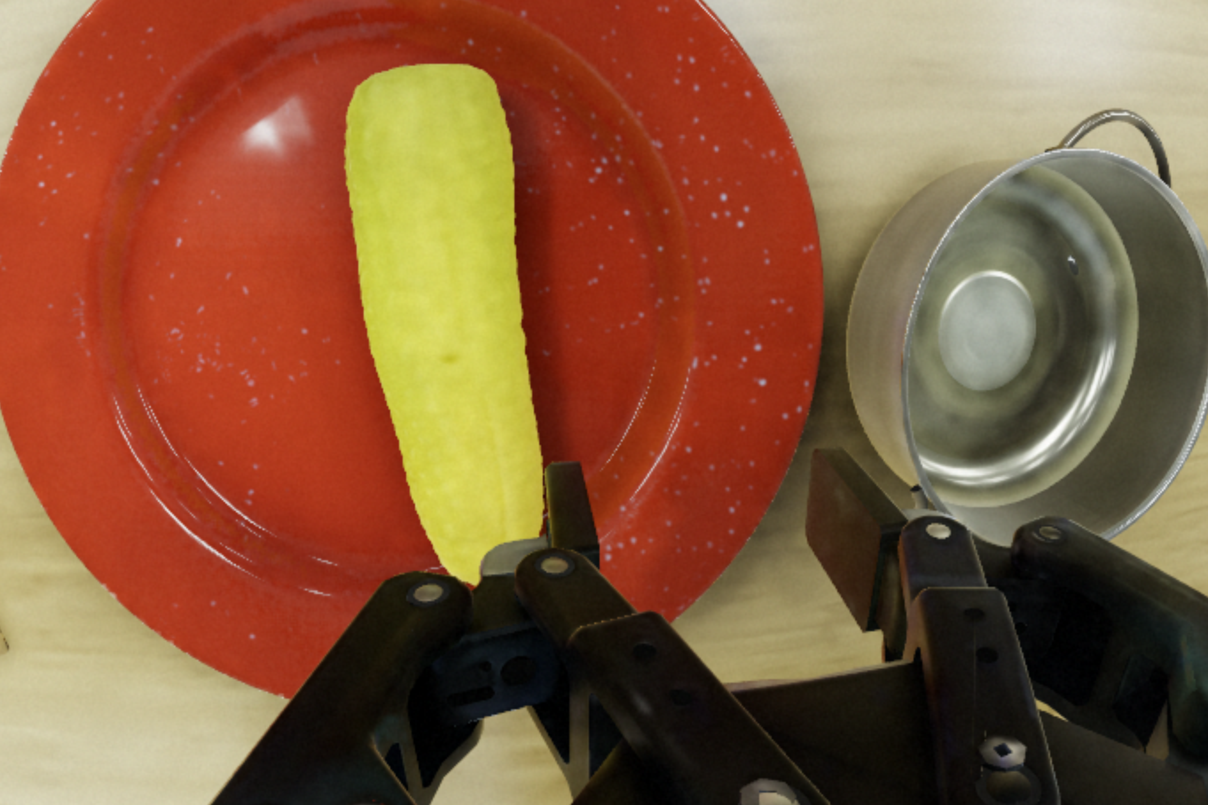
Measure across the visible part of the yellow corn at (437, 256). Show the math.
Physical span: about 14.1 cm
Opposite edges: (419, 65), (469, 583)
Span in pixels = sqrt((469 - 419)^2 + (583 - 65)^2) = 520 px
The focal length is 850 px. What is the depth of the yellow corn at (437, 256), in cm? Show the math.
Distance from the camera = focal length * physical span / span in pixels = 850 * 14.1 / 520 = 23.0 cm
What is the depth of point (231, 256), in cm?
25.1
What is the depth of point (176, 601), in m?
0.250
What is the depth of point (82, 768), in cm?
28.5
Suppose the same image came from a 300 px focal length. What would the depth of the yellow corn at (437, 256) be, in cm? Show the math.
Distance from the camera = focal length * physical span / span in pixels = 300 * 14.1 / 520 = 8.1 cm
